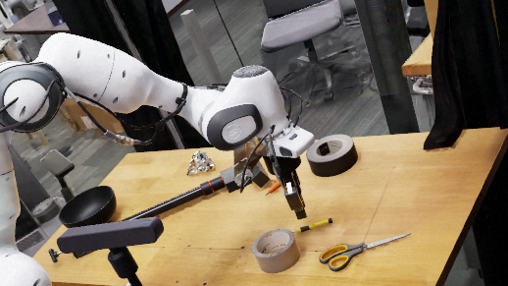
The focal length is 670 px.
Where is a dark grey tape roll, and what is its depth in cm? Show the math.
Pixel: (344, 156)
Edge pixels: (308, 163), (355, 147)
Span in pixels = √((355 − 308)² + (163 − 147)²) = 50 px
Actual span ≈ 12.4 cm
Depth = focal length × actual span ÷ span in pixels = 670 × 12.4 ÷ 50 = 166.2 cm
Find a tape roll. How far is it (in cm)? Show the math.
Pixel: (292, 252)
Edge pixels: (256, 260), (296, 241)
Span in pixels = √((296 − 256)² + (260 − 241)²) = 44 px
Actual span ≈ 9.6 cm
Depth = focal length × actual span ÷ span in pixels = 670 × 9.6 ÷ 44 = 146.2 cm
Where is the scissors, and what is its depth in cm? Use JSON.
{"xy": [346, 254], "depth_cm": 140.4}
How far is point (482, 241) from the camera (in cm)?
172.1
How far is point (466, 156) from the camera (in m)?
1.549
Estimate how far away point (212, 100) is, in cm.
132.6
